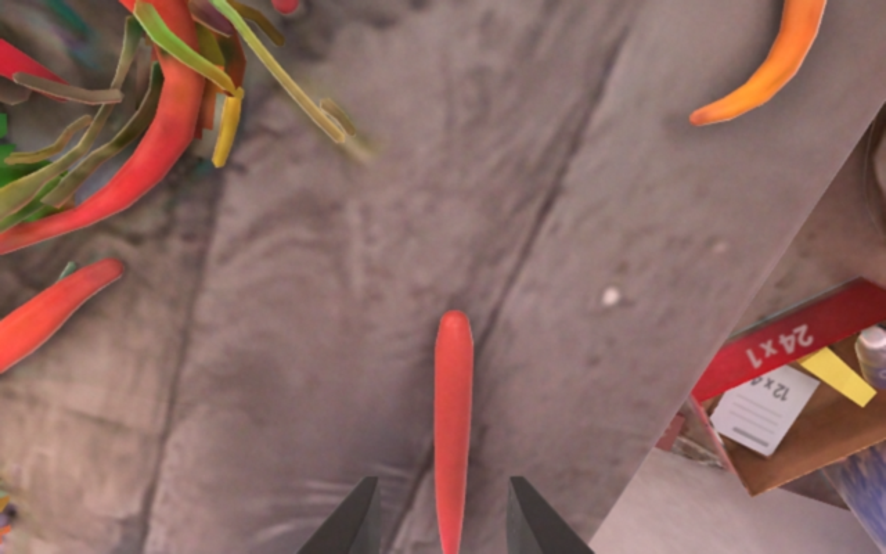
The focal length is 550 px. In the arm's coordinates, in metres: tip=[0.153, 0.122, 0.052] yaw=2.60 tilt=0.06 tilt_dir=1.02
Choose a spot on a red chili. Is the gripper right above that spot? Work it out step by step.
Red chili: pixel (456, 388)
Where the gripper would land: (444, 458)
Error right in the picture ≈ 0.003 m
Error up in the picture ≈ 0.019 m
Picture right, in the arm's axes = (cos(yaw), sin(yaw)) = (cos(2.60), sin(2.60)) = (-0.857, 0.516)
Picture up, in the arm's axes = (-sin(yaw), cos(yaw)) = (-0.516, -0.857)
Move = error right × picture right + error up × picture up = 0.003 × (-0.857, 0.516) + 0.019 × (-0.516, -0.857) = (-0.012, -0.015) m
Target = tip + move = (0.153, 0.122) + (-0.012, -0.015) = (0.141, 0.107) m
Length of the move = √((-0.012)² + (-0.015)²) = 0.019 m
Lined up (within 0.02 m)? 0.019 < 0.02, so yes
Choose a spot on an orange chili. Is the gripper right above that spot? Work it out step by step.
Orange chili: pixel (800, 36)
Where the gripper would land: (444, 458)
Error right in the picture ≈ 0.056 m
Error up in the picture ≈ 0.086 m
Picture right, in the arm's axes = (cos(yaw), sin(yaw)) = (cos(2.60), sin(2.60)) = (-0.857, 0.516)
Picture up, in the arm's axes = (-sin(yaw), cos(yaw)) = (-0.516, -0.857)
Move = error right × picture right + error up × picture up = 0.056 × (-0.857, 0.516) + 0.086 × (-0.516, -0.857) = (-0.092, -0.045) m
Target = tip + move = (0.153, 0.122) + (-0.092, -0.045) = (0.061, 0.077) m
Length of the move = √((-0.092)² + (-0.045)²) = 0.102 m
Lined up (within 0.02 m)? 0.102 ≥ 0.02, so no
